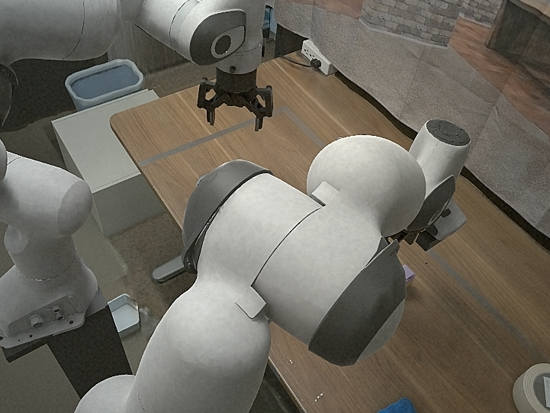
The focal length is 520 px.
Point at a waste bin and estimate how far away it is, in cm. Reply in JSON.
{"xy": [127, 82], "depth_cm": 261.6}
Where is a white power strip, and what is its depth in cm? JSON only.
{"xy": [308, 53], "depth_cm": 168.8}
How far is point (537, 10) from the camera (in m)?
1.020
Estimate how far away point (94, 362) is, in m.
1.245
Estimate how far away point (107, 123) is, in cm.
227.9
